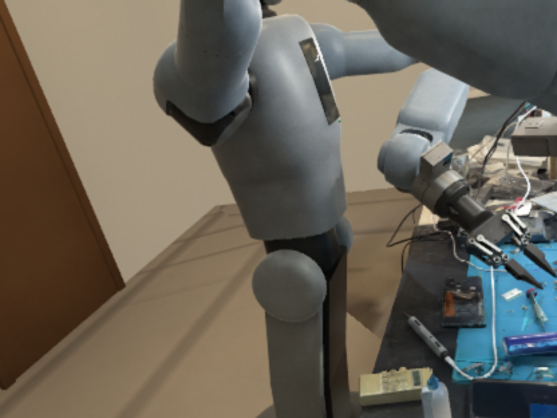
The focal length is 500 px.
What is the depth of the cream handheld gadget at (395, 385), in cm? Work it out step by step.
Physical span ≈ 5.1 cm
Edge pixels: (394, 369), (397, 401)
Span in pixels = √((397 − 394)² + (401 − 369)²) = 32 px
Distance from the camera = focal length × physical span ÷ span in pixels = 500 × 5.1 ÷ 32 = 79.7 cm
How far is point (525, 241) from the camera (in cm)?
74.8
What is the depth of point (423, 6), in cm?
39.8
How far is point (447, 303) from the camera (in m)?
0.961
